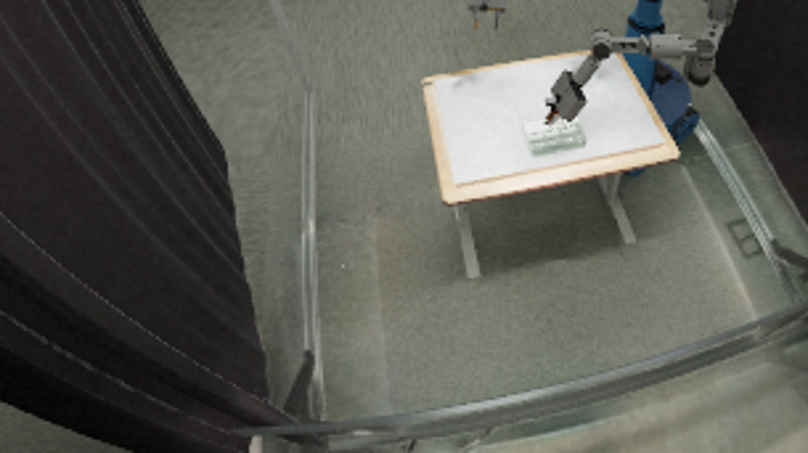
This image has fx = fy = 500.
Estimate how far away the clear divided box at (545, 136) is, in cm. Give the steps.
True size ~ 19.7 cm
Edge pixels: (524, 138), (585, 133)
Size in pixels = sqrt((585 - 524)**2 + (138 - 133)**2) = 61 px
Depth = focal length * true size / size in pixels = 500 * 19.7 / 61 = 161.5 cm
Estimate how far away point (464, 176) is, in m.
1.542
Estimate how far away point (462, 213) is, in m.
2.015
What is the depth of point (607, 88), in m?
1.718
